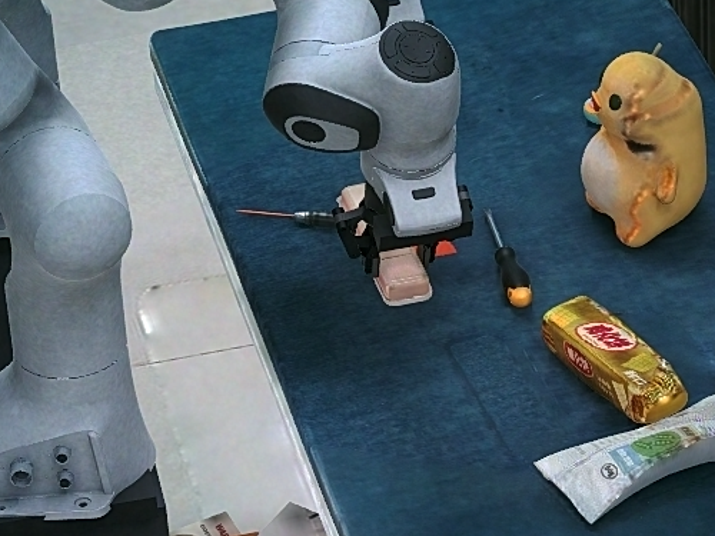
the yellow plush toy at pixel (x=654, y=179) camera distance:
380 cm
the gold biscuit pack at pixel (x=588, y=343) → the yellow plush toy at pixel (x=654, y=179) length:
25 cm
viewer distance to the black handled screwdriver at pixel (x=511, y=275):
378 cm
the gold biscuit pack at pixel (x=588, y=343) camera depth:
364 cm
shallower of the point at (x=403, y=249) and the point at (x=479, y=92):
the point at (x=403, y=249)
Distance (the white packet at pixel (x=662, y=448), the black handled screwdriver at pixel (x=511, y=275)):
35 cm
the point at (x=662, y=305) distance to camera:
377 cm
